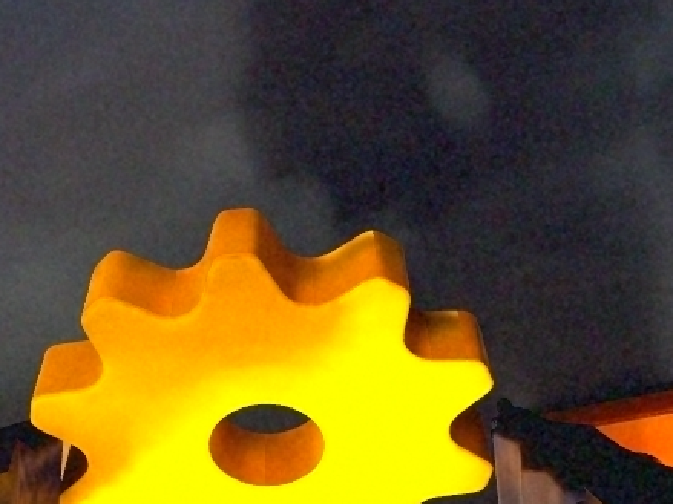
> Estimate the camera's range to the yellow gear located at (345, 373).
0.112 m
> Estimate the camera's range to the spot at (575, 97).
0.153 m
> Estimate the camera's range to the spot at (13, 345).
0.175 m
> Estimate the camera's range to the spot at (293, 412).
0.187 m
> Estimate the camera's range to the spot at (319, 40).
0.146 m
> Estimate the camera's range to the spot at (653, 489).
0.095 m
